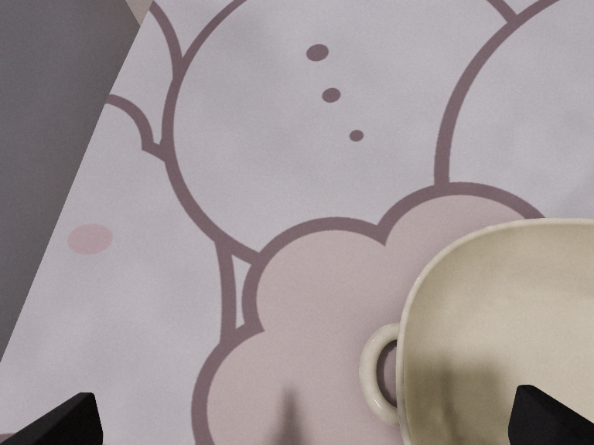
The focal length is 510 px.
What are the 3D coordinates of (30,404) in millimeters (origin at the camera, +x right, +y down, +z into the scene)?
(-169, 116, 322)

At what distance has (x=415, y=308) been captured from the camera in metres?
0.266

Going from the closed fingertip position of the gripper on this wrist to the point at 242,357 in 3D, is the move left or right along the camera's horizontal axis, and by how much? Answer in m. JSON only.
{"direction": "left", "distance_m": 0.035}

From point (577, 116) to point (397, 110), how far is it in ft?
0.394

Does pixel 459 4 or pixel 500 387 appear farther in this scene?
pixel 459 4

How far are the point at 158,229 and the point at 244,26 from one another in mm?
197

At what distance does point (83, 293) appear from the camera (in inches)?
13.79

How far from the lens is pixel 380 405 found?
0.240 metres

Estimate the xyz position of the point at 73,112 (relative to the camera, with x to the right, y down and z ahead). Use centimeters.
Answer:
(-36.8, -18.1, 83.3)

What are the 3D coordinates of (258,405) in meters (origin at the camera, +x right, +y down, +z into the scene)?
(-0.022, 0.108, 0.297)

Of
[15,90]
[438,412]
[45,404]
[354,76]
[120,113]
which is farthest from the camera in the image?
[15,90]

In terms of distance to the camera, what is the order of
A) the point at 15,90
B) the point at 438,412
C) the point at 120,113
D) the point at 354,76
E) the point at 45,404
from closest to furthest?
the point at 438,412 < the point at 45,404 < the point at 354,76 < the point at 120,113 < the point at 15,90

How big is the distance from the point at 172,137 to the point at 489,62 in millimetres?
247

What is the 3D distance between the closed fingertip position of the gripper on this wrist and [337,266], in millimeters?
219

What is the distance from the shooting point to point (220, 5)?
455 mm

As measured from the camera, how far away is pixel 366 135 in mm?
367

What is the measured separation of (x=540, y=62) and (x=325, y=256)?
21.3 centimetres

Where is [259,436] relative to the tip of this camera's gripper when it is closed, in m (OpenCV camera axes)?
(-0.023, 0.082, 0.180)

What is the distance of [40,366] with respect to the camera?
33.2cm

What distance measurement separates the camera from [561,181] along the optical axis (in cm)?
32.6

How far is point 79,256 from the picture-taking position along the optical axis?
36.4 centimetres

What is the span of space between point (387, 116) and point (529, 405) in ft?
0.969

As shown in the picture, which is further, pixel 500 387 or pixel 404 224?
pixel 404 224

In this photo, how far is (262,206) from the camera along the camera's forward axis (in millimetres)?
356

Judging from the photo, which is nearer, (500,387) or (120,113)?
(500,387)

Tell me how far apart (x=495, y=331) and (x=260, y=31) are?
0.304m

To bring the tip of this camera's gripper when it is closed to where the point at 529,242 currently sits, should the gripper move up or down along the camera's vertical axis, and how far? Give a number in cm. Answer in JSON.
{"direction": "up", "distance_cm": 3.0}
